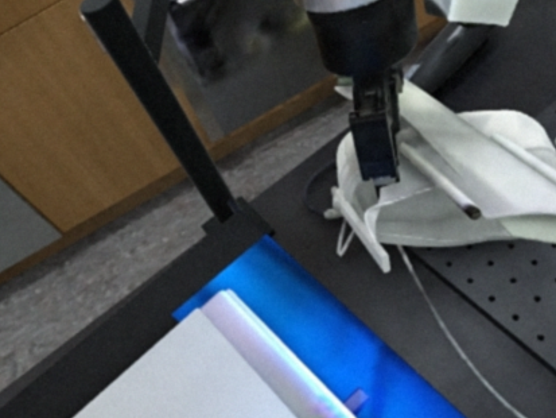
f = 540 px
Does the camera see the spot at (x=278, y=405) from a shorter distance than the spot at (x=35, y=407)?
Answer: Yes
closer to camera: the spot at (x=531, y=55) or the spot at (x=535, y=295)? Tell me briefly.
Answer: The spot at (x=535, y=295) sits closer.
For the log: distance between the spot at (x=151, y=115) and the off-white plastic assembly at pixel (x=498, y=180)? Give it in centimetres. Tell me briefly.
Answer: Looks like 28.1 cm.
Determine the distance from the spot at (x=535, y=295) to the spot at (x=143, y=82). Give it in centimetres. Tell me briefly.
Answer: Estimated: 36.9 cm.
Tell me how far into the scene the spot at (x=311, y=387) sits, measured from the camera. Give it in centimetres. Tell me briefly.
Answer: Close to 35.2 cm.
